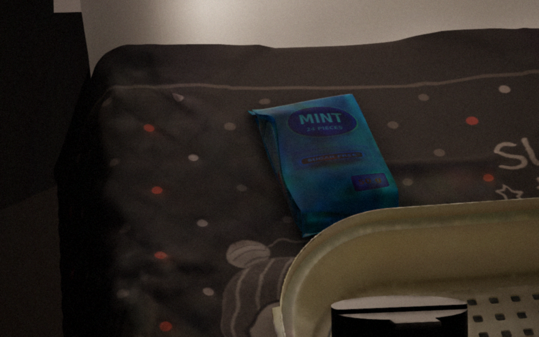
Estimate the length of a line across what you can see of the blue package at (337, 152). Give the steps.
Physical size ≈ 8.1 cm
Edges: (276, 178), (373, 137)
Apparent size = √((373 - 276)² + (178 - 137)²) = 105 px
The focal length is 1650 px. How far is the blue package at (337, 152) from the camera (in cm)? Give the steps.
Depth = focal length × physical size / apparent size = 1650 × 8.1 / 105 = 127.3 cm
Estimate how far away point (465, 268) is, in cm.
117.7
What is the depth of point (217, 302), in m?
1.151
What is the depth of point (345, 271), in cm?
115.3
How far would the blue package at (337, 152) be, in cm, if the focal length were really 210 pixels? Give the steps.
Depth = focal length × physical size / apparent size = 210 × 8.1 / 105 = 16.2 cm
